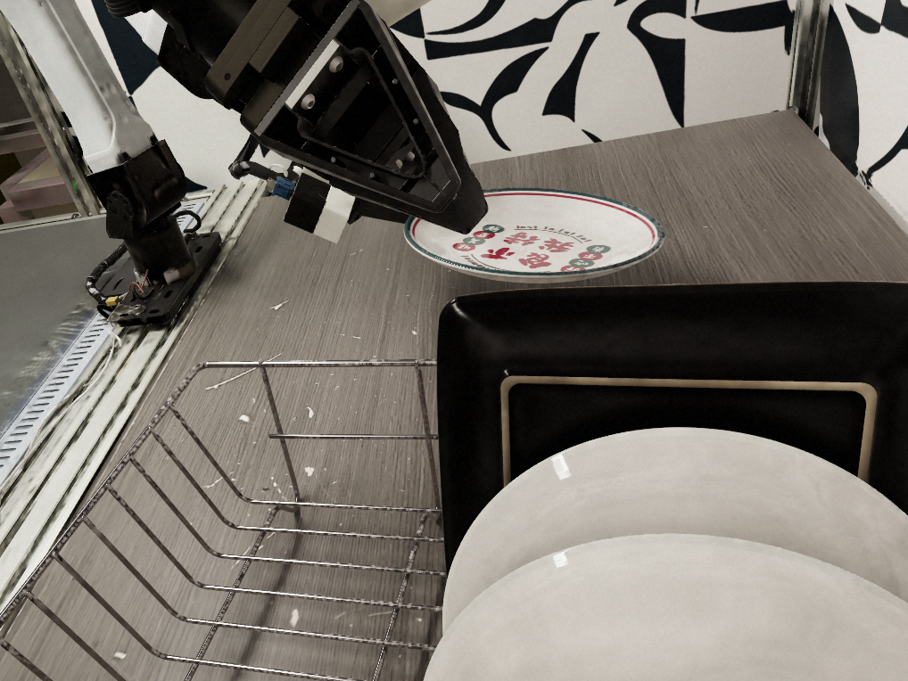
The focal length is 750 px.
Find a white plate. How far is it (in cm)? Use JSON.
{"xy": [524, 219], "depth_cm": 65.5}
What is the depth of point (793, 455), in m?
0.264
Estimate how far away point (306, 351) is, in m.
0.725
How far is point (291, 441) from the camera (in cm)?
62.0
